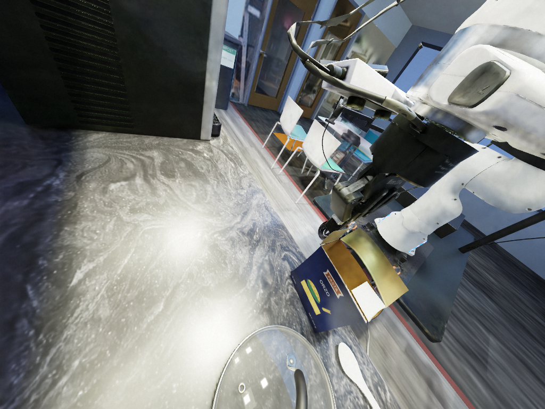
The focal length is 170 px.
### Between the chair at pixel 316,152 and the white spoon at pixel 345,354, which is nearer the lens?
Should be the white spoon.

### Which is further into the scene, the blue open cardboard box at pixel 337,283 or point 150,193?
Point 150,193 sits farther back.

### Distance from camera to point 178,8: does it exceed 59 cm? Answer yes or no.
no

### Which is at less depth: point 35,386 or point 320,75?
That's point 320,75.

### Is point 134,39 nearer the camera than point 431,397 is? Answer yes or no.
yes

